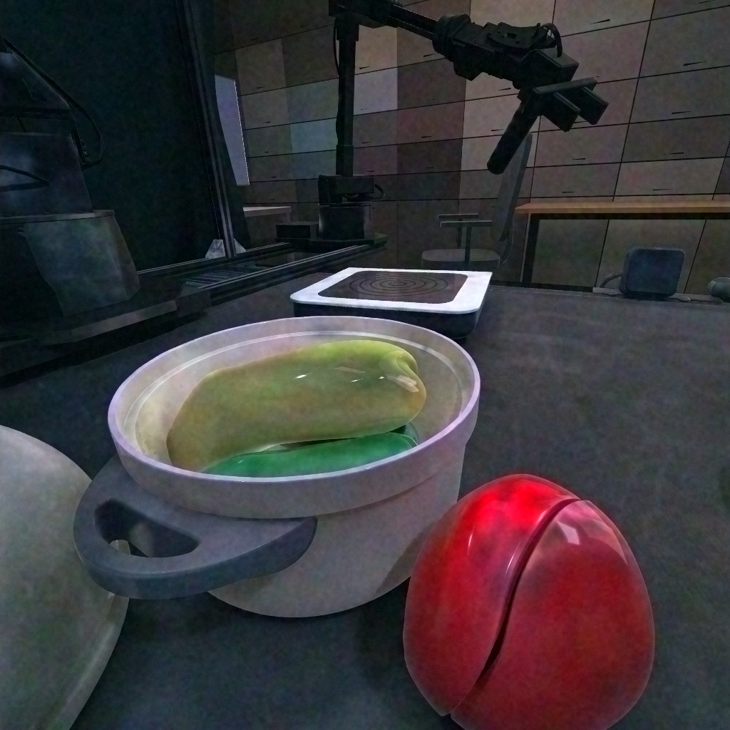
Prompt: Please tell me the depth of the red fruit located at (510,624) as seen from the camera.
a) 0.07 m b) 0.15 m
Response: a

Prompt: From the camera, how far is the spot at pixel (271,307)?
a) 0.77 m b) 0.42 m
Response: b

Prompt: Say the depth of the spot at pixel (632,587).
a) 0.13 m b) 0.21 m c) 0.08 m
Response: c

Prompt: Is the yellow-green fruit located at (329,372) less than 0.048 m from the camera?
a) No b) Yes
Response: a

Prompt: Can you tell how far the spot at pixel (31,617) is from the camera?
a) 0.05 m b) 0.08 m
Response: b

